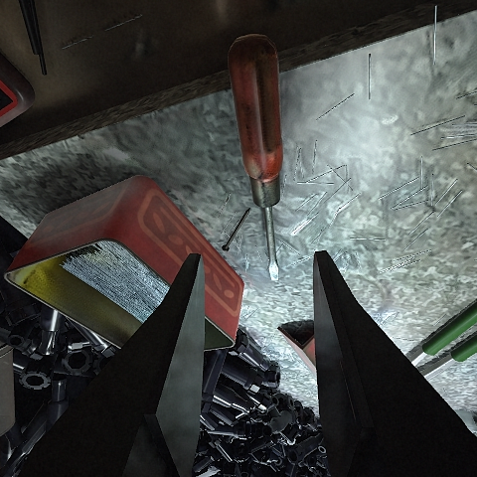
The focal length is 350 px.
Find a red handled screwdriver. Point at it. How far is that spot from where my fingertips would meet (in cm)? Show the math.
Where the fingertips would meet: at (260, 277), depth ≈ 13.9 cm
Red handled screwdriver: at (266, 144), depth ≈ 15.8 cm
Forward = object depth − fingertip depth = 15.8 − 13.9 = 1.9 cm
Right of the fingertips ≈ 0.3 cm
Down from the fingertips ≈ -5.8 cm
Distance = √(forward² + right² + down²) = √(1.9² + 0.3² + (-5.8)²) = 6.1 cm
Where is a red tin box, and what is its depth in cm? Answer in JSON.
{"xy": [140, 223], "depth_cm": 18.5}
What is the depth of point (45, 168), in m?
0.208
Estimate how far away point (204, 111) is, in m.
0.171
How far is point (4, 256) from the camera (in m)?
0.273
